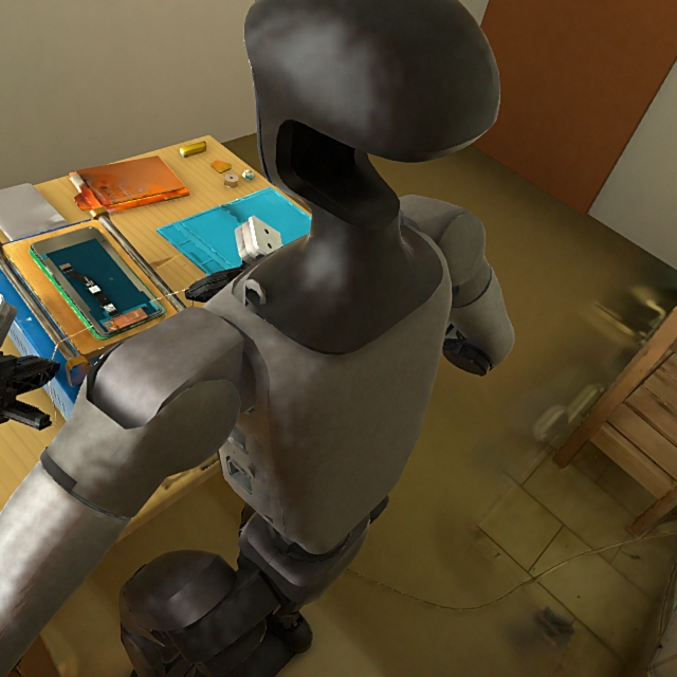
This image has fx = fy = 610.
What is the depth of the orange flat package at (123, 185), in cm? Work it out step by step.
Actual span ≈ 15.3 cm
Opposite edges: (76, 194), (176, 176)
Span in pixels = √((176 − 76)² + (194 − 176)²) = 102 px
Depth = focal length × actual span / span in pixels = 610 × 15.3 / 102 = 91.5 cm
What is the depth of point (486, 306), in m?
0.609
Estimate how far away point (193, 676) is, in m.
1.012
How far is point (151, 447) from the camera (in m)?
0.357
